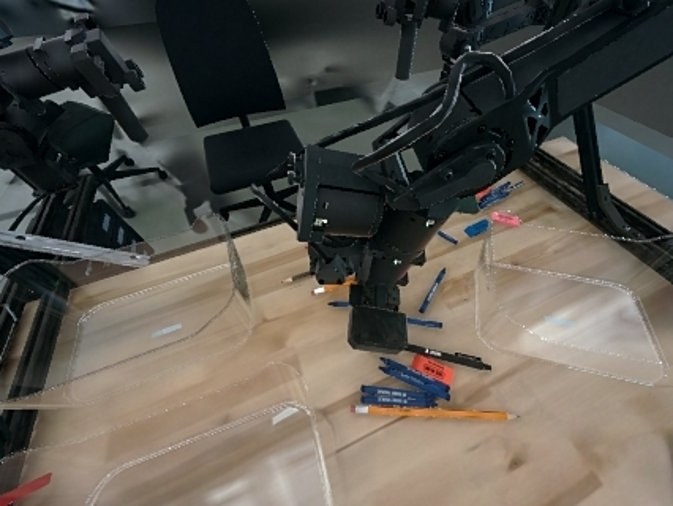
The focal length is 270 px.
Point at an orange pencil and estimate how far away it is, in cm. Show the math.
Pixel: (500, 416)
Edge pixels: (350, 408), (519, 416)
Apparent span = √((519 - 350)² + (416 - 408)²) = 169 px
Physical span ≈ 18.7 cm
Depth = focal length · physical span / apparent span = 270 · 18.7 / 169 = 29.9 cm
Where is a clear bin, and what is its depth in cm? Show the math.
Pixel: (135, 339)
Edge pixels: (79, 259), (116, 395)
Apparent span = √((116 - 79)² + (395 - 259)²) = 141 px
Physical span ≈ 17.9 cm
Depth = focal length · physical span / apparent span = 270 · 17.9 / 141 = 34.3 cm
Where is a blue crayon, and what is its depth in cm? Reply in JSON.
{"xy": [436, 392], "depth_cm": 31.4}
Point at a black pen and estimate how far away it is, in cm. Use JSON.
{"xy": [465, 362], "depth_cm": 33.2}
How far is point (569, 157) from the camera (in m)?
0.608
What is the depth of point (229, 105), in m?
1.416
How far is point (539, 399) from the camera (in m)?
0.315
